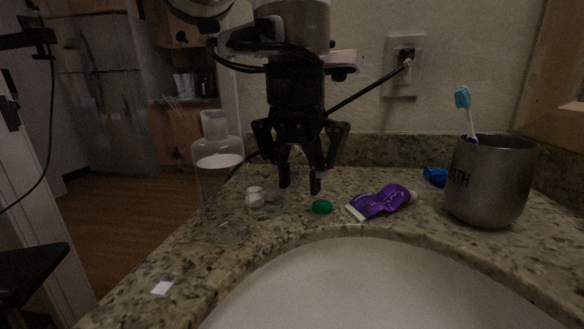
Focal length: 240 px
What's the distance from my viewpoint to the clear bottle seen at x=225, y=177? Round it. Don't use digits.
Twenty-six centimetres.
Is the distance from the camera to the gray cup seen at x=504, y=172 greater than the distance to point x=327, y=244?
No.
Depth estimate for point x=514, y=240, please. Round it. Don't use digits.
Twenty-nine centimetres.
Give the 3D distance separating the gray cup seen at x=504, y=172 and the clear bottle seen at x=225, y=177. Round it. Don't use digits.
Thirty-one centimetres.
